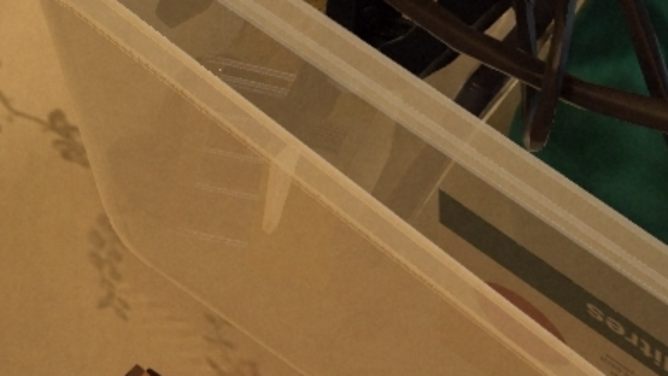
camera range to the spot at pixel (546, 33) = 46.0 in
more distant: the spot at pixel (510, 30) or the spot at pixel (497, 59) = The spot at pixel (510, 30)
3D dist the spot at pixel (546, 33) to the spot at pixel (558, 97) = 5.5 in
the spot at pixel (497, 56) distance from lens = 41.4 in
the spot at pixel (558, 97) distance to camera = 40.6 in
